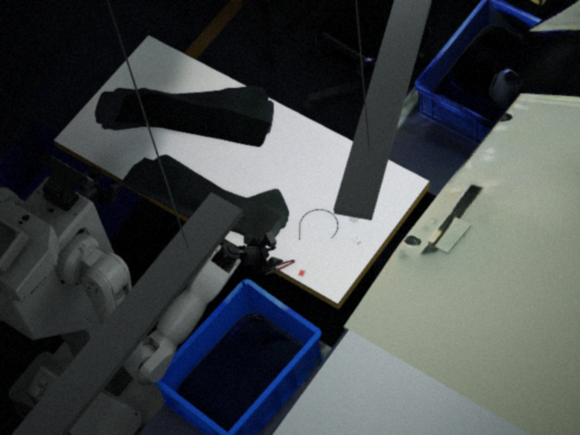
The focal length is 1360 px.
> Any idea how far point (425, 57) is from the black fabric panel at (252, 128)?
4.3 ft
> Any idea how far point (435, 68) is from point (49, 246)?
5.9 ft
> Any idea how far point (310, 387) is from point (340, 56)?
5.1 ft
> Any idea how far point (121, 116) is from point (195, 94)?
0.9 ft
